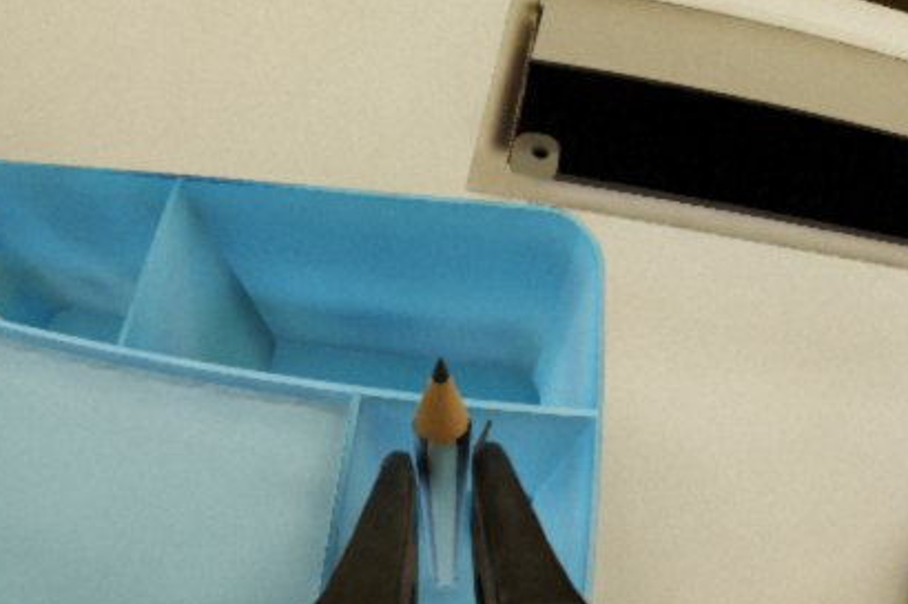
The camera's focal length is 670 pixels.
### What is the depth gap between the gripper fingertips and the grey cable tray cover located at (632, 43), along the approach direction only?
20.1 centimetres

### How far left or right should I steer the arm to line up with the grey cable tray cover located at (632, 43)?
8.1 centimetres right

